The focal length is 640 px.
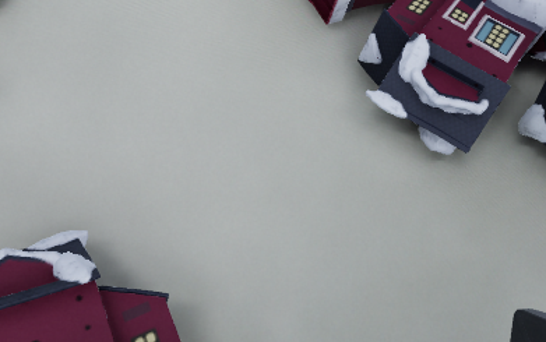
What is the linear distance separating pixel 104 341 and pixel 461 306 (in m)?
0.189

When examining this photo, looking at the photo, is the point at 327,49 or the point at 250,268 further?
the point at 327,49

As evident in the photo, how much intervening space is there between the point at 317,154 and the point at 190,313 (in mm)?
121

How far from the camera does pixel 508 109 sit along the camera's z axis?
42.6 centimetres

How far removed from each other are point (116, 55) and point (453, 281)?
0.232 metres

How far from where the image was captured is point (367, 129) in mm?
392

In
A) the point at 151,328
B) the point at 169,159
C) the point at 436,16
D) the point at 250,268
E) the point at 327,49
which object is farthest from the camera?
the point at 327,49

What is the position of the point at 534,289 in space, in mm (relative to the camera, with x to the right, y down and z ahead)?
(139, 63, 355)

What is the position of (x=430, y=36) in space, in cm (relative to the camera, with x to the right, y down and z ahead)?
(9.1, -7.7, 37.0)

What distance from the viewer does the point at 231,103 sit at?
1.248ft

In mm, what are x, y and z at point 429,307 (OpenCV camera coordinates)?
(79, 69, 336)

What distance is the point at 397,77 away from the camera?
1.201ft

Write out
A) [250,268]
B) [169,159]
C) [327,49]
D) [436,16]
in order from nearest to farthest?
[250,268], [169,159], [436,16], [327,49]

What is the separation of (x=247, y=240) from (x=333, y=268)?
46mm

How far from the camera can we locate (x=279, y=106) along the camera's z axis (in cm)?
38.7

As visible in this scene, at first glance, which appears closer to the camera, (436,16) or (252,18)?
(436,16)

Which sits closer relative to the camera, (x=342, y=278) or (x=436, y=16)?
(x=342, y=278)

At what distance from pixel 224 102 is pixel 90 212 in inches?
4.17

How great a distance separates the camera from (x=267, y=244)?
335 millimetres

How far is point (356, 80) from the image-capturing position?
0.412 m

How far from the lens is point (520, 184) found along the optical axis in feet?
1.290

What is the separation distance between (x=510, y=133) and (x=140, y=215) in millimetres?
240

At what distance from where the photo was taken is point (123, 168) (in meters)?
0.341
